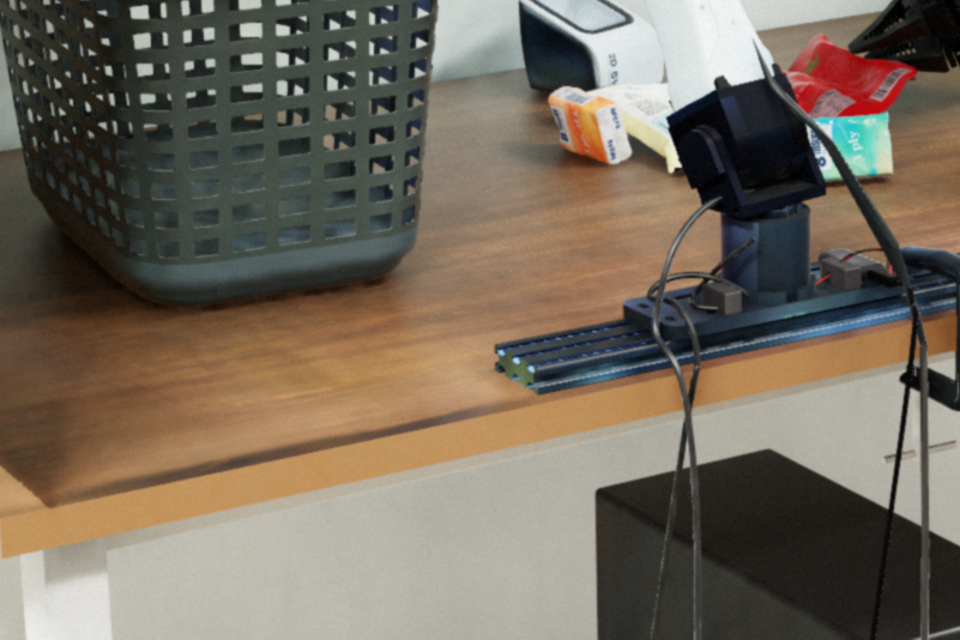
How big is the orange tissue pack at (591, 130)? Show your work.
Actual size ≈ 6.6 cm
Endpoints: (579, 88), (600, 161)
Size in the image = √((600 - 579)² + (161 - 88)²) = 76 px
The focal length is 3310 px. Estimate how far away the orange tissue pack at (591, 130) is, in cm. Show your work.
Distance from the camera = focal length · actual size / size in the image = 3310 · 6.6 / 76 = 287.4 cm
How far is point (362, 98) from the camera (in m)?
2.370
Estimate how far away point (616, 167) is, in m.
2.738
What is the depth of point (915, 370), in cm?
239.9
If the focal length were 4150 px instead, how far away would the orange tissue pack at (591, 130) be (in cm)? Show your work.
Distance from the camera = focal length · actual size / size in the image = 4150 · 6.6 / 76 = 360.4 cm
